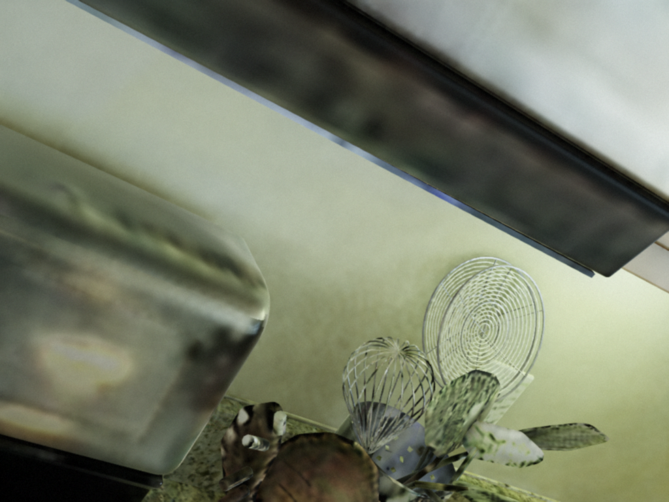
farther from viewpoint the large wire whisk at (363,440) vs point (562,340): point (562,340)
depth at the spatula at (480,435) (meters): 0.832
sensor-to-green mottled utensil at (449,426) distance (meters): 0.801
distance from camera to the kitchen utensil at (507,393) (meters): 0.879
